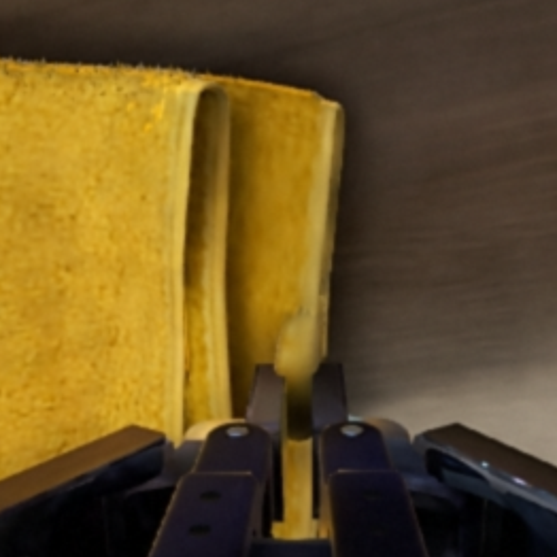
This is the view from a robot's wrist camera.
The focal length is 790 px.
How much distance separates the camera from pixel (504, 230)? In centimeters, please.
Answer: 18.4cm
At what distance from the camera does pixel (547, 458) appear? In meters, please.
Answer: 0.189m
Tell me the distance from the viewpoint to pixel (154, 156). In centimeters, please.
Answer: 17.3cm
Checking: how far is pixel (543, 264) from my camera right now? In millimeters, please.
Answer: 183mm
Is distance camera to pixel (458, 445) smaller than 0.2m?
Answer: yes
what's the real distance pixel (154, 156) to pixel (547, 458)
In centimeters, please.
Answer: 11.7cm
